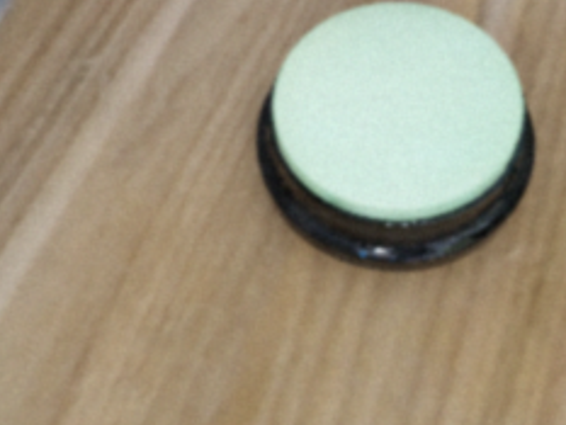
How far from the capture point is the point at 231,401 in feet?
0.625

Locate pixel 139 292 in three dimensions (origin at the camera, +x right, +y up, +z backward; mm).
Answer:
(-48, -26, -205)

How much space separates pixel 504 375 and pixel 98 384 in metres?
0.119

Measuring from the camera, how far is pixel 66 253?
0.694 feet

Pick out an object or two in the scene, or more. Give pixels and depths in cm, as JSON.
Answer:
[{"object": "round button", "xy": [416, 139], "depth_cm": 17.7}]

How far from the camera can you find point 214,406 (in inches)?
7.49

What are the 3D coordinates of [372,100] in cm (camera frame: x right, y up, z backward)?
(2.6, 3.3, -18.2)

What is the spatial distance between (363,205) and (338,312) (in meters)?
0.039

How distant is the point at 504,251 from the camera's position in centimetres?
19.9

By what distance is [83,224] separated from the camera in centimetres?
21.5

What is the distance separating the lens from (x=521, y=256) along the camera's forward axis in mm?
198

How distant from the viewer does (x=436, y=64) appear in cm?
18.5

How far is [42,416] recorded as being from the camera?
7.61 inches
